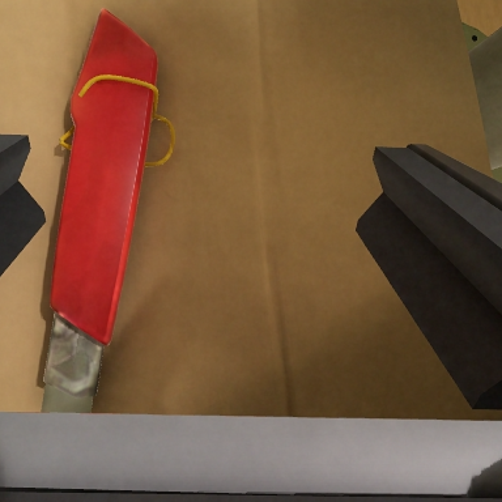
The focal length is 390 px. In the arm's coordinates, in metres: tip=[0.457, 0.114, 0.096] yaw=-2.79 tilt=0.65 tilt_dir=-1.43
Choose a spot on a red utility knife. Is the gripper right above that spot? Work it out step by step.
Red utility knife: at (119, 58)
Where the gripper would land: (181, 211)
Offset right in the picture ≈ -0.028 m
Offset up in the picture ≈ 0.057 m
Picture right, in the arm's axes = (cos(yaw), sin(yaw)) = (cos(-2.79), sin(-2.79)) = (-0.939, -0.344)
Picture up, in the arm's axes = (-sin(yaw), cos(yaw)) = (0.344, -0.939)
Move = offset right × picture right + offset up × picture up = -0.028 × (-0.939, -0.344) + 0.057 × (0.344, -0.939) = (0.046, -0.044) m
Target = tip + move = (0.457, 0.114) + (0.046, -0.044) = (0.503, 0.070) m
Length of the move = √(0.046² + (-0.044)²) = 0.064 m
Lined up (within 0.02 m)? 0.064 ≥ 0.02, so no
